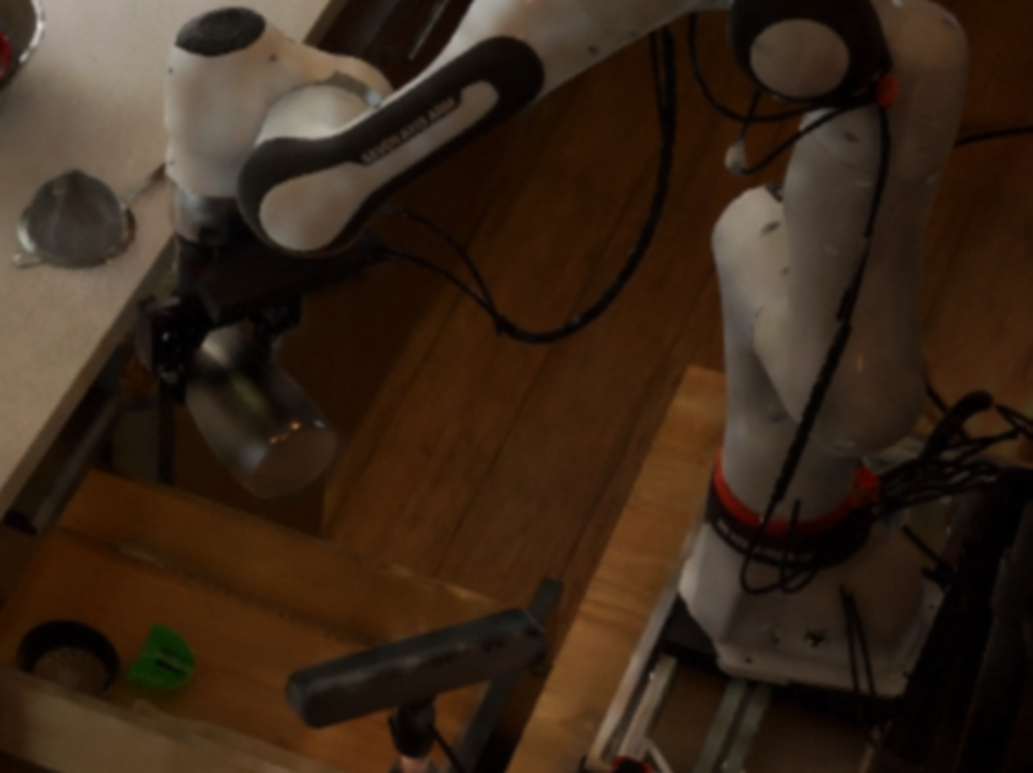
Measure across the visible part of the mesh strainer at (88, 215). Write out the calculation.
True span ≈ 8.1 cm
Edges: (88, 174), (90, 267)
Span in pixels = √((90 − 88)² + (267 − 174)²) = 93 px
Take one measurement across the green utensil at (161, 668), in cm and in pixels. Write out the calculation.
True span ≈ 5.4 cm
Edges: (152, 689), (178, 633)
Span in pixels = √((178 − 152)² + (689 − 633)²) = 62 px
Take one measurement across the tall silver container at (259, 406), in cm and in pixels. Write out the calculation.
True span ≈ 8.6 cm
Edges: (213, 452), (289, 377)
Span in pixels = √((289 − 213)² + (452 − 377)²) = 107 px
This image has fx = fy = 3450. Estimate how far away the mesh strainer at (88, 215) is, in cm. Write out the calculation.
Depth = focal length × true span / span in pixels = 3450 × 8.1 / 93 = 300.5 cm
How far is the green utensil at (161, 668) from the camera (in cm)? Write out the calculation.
Depth = focal length × true span / span in pixels = 3450 × 5.4 / 62 = 300.5 cm
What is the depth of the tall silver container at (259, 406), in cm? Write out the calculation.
Depth = focal length × true span / span in pixels = 3450 × 8.6 / 107 = 277.3 cm
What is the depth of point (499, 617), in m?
2.199
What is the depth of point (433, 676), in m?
2.164
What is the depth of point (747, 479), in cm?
278.4
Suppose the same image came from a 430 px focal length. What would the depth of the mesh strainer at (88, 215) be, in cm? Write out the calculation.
Depth = focal length × true span / span in pixels = 430 × 8.1 / 93 = 37.5 cm
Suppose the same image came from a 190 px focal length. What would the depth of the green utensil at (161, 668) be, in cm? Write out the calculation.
Depth = focal length × true span / span in pixels = 190 × 5.4 / 62 = 16.5 cm
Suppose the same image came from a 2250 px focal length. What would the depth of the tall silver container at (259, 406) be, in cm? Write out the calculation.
Depth = focal length × true span / span in pixels = 2250 × 8.6 / 107 = 180.8 cm
